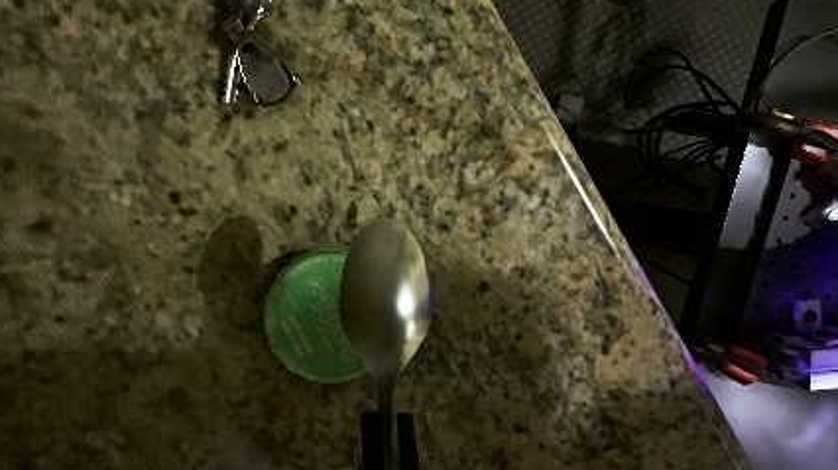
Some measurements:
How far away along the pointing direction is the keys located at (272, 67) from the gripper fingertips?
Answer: 0.072 m
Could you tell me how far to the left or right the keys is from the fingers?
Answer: 0.054 m to the left
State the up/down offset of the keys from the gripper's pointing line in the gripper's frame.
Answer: 0.151 m up
